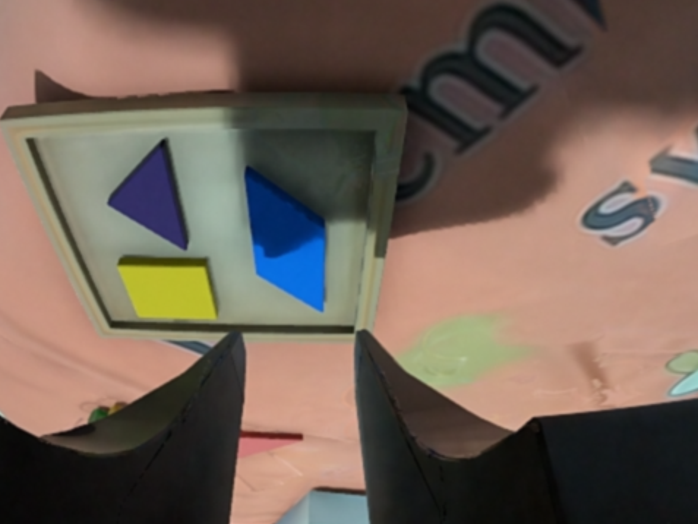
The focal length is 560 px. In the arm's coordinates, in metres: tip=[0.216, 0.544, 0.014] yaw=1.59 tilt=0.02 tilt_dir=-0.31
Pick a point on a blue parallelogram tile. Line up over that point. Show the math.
Blue parallelogram tile: pixel (300, 255)
Where the gripper would land: (299, 236)
Offset right in the image ≈ 0.001 m
Offset up in the image ≈ -0.009 m
Image right, in the arm's axes = (cos(yaw), sin(yaw)) = (cos(1.59), sin(1.59)) = (-0.019, 1.000)
Image up, in the arm's axes = (-sin(yaw), cos(yaw)) = (-1.000, -0.019)
Move = offset right * image right + offset up * image up = 0.001 * (-0.019, 1.000) + (-0.009) * (-1.000, -0.019) = (0.009, 0.001) m
Target = tip + move = (0.216, 0.544) + (0.009, 0.001) = (0.225, 0.545) m
Length of the move = sqrt(0.009^2 + 0.001^2) = 0.009 m
Lined up already (within 0.02 m)? 0.009 < 0.02, so yes
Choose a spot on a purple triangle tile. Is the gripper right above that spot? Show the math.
Purple triangle tile: pixel (155, 196)
Where the gripper would land: (299, 236)
Offset right in the image ≈ -0.040 m
Offset up in the image ≈ 0.017 m
Image right, in the arm's axes = (cos(yaw), sin(yaw)) = (cos(1.59), sin(1.59)) = (-0.019, 1.000)
Image up, in the arm's axes = (-sin(yaw), cos(yaw)) = (-1.000, -0.019)
Move = offset right * image right + offset up * image up = -0.040 * (-0.019, 1.000) + 0.017 * (-1.000, -0.019) = (-0.016, -0.040) m
Target = tip + move = (0.216, 0.544) + (-0.016, -0.040) = (0.200, 0.504) m
Length of the move = sqrt((-0.016)^2 + (-0.040)^2) = 0.043 m
Lined up (within 0.02 m)? 0.043 >= 0.02, so no
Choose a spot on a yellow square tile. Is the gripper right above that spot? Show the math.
Yellow square tile: pixel (188, 289)
Where the gripper would land: (299, 236)
Offset right in the image ≈ -0.038 m
Offset up in the image ≈ -0.026 m
Image right, in the arm's axes = (cos(yaw), sin(yaw)) = (cos(1.59), sin(1.59)) = (-0.019, 1.000)
Image up, in the arm's axes = (-sin(yaw), cos(yaw)) = (-1.000, -0.019)
Move = offset right * image right + offset up * image up = -0.038 * (-0.019, 1.000) + (-0.026) * (-1.000, -0.019) = (0.027, -0.038) m
Target = tip + move = (0.216, 0.544) + (0.027, -0.038) = (0.243, 0.506) m
Length of the move = sqrt(0.027^2 + (-0.038)^2) = 0.047 m
Lined up (within 0.02 m)? 0.047 >= 0.02, so no
